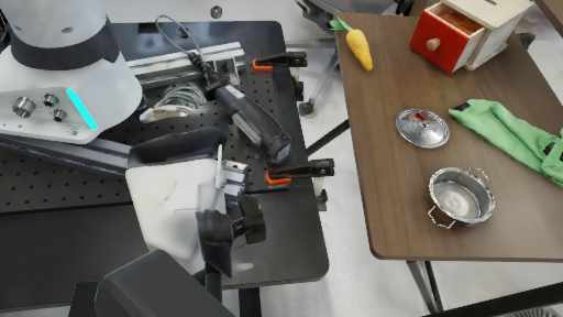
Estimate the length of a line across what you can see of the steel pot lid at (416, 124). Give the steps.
Real span ≈ 9.9 cm
Edge pixels: (398, 115), (447, 140)
Span in pixels = √((447 - 398)² + (140 - 115)²) = 55 px
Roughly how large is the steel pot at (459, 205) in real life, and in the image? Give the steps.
Real span ≈ 10.0 cm
Edge pixels: (426, 199), (492, 195)
Span in pixels = √((492 - 426)² + (199 - 195)²) = 66 px
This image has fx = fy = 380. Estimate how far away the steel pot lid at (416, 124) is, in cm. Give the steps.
Distance from the camera = focal length · real span / span in pixels = 380 · 9.9 / 55 = 68.4 cm
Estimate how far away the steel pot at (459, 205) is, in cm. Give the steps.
Distance from the camera = focal length · real span / span in pixels = 380 · 10.0 / 66 = 57.6 cm
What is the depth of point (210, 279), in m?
0.316
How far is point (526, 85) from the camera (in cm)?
80.9
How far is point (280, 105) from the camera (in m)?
0.711
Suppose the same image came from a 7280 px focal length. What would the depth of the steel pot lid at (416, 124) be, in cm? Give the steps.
Distance from the camera = focal length · real span / span in pixels = 7280 · 9.9 / 55 = 1310.4 cm
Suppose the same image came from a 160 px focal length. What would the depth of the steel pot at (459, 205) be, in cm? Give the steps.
Distance from the camera = focal length · real span / span in pixels = 160 · 10.0 / 66 = 24.2 cm
